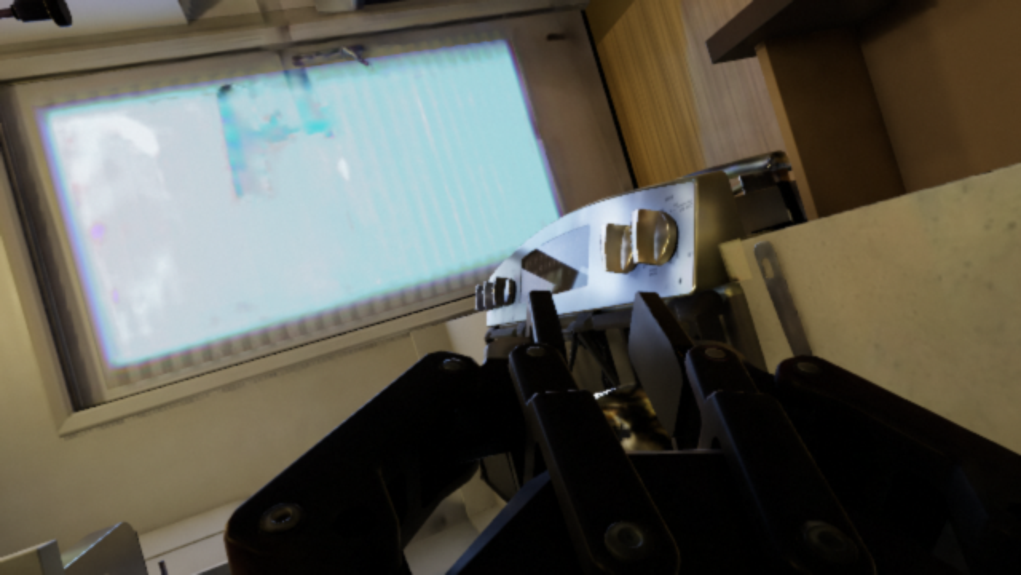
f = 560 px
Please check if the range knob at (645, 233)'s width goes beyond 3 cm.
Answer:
yes
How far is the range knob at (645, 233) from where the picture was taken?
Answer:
54.4 cm
